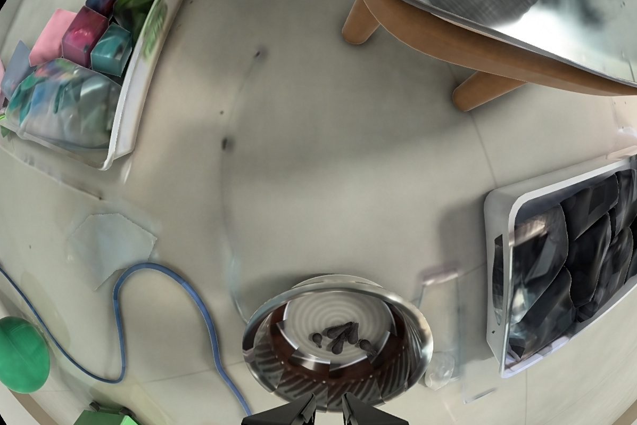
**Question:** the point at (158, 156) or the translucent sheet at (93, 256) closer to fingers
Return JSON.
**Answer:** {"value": "point at (158, 156)"}

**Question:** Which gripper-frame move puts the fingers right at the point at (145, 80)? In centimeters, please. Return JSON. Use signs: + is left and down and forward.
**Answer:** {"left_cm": 18.0, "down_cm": -25.7, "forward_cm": 1.2}

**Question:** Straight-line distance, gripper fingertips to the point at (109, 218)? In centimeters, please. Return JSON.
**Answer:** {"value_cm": 30.6}

